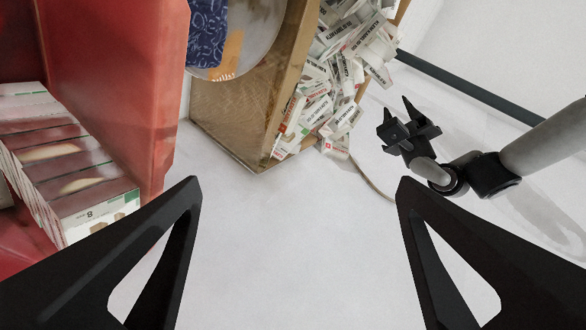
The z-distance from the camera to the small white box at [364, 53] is 0.54 meters.
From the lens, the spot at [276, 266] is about 0.38 meters away.
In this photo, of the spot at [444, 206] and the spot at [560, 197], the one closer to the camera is the spot at [444, 206].
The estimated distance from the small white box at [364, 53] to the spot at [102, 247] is 0.56 meters.
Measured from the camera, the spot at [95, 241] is 0.07 meters away.
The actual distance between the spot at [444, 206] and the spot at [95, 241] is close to 0.10 meters.
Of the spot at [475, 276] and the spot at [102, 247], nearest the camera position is the spot at [102, 247].
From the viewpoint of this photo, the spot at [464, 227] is 0.08 meters away.
